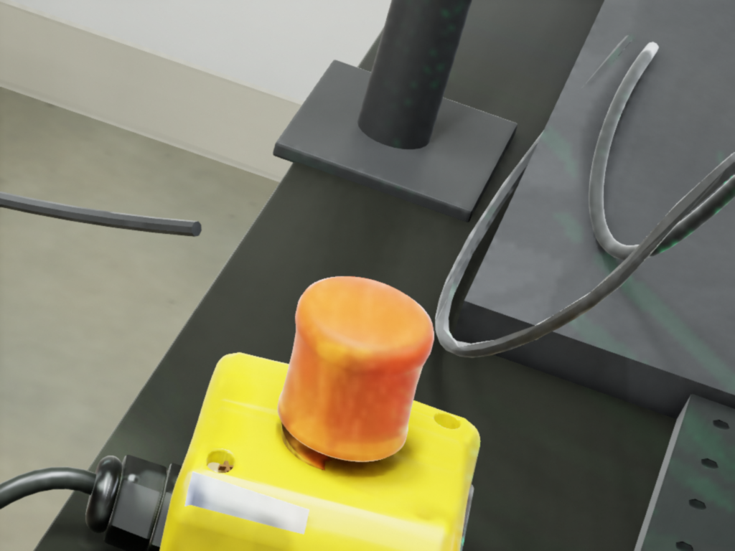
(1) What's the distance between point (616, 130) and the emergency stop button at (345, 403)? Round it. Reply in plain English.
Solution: Taking depth into account, point (616, 130) and the emergency stop button at (345, 403) are 36 centimeters apart.
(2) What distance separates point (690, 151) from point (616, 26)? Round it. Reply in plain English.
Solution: distance from point (690, 151) to point (616, 26) is roughly 10 centimeters
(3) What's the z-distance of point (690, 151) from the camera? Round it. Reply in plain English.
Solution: Looking through the camera, point (690, 151) is about 109 centimeters away.
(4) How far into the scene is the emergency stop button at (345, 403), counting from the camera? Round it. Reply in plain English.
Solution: Relative to the camera, the emergency stop button at (345, 403) sits at a depth of 76 centimeters.
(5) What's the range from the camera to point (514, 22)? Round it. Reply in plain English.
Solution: Measured from the camera, point (514, 22) is 119 centimeters away.
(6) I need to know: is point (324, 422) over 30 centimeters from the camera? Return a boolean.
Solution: true
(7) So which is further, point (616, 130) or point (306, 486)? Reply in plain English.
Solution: Ranking point (616, 130) and point (306, 486) by depth, the farther comes out as point (616, 130).
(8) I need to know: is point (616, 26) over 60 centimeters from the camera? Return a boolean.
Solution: true
